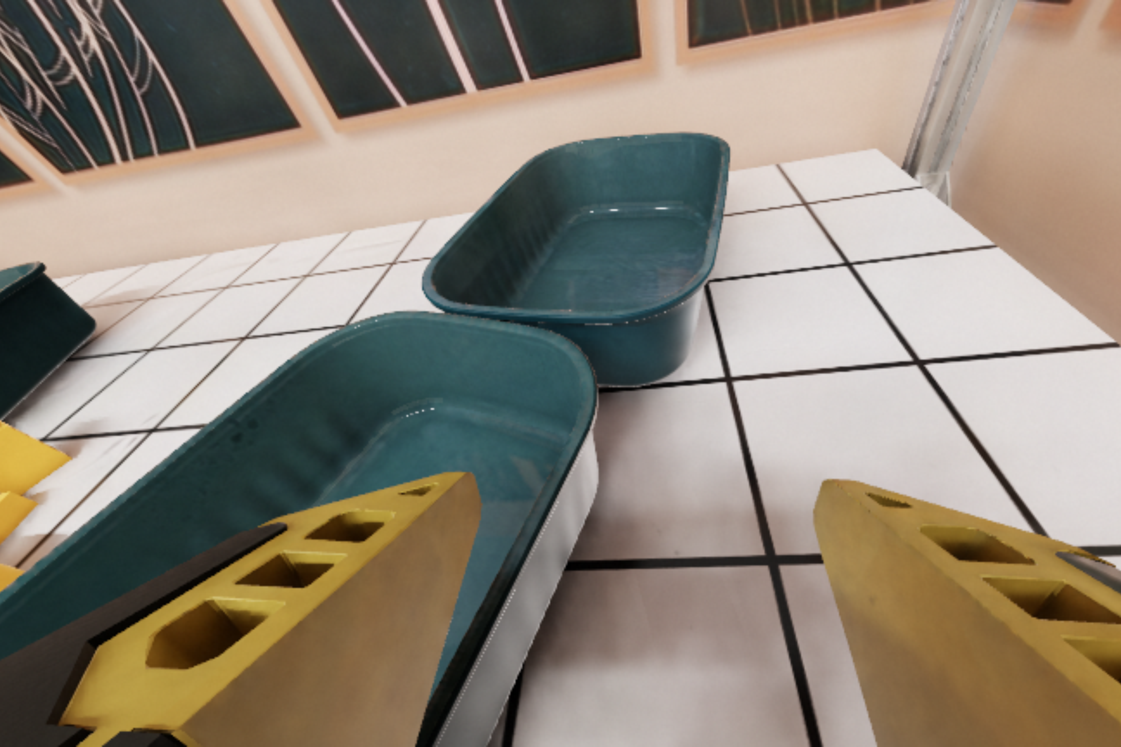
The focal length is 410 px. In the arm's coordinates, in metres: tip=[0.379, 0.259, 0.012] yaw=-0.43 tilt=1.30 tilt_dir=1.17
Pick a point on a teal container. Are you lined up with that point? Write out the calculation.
Teal container: pixel (590, 218)
Spot straight below the gripper: (666, 602)
Offset right in the image ≈ -0.059 m
Offset up in the image ≈ 0.330 m
Image right, in the arm's axes = (cos(yaw), sin(yaw)) = (cos(-0.43), sin(-0.43)) = (0.909, -0.417)
Image up, in the arm's axes = (-sin(yaw), cos(yaw)) = (0.417, 0.909)
Move = offset right · image right + offset up · image up = -0.059 · (0.909, -0.417) + 0.330 · (0.417, 0.909) = (0.084, 0.325) m
Target = tip + move = (0.379, 0.259) + (0.084, 0.325) = (0.463, 0.584) m
Distance to move = √(0.084² + 0.325²) = 0.336 m
Lined up (within 0.02 m)? 0.336 ≥ 0.02, so no
